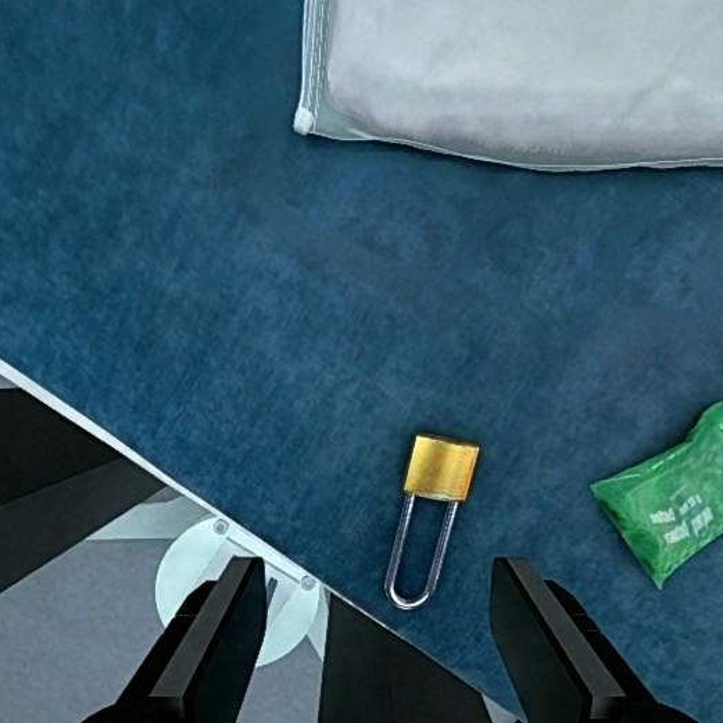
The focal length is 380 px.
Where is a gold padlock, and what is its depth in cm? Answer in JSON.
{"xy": [453, 458], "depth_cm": 21.4}
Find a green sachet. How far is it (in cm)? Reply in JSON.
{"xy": [639, 500], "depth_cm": 22.2}
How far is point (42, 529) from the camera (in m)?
0.361
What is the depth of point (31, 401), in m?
0.416
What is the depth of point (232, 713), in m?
0.071
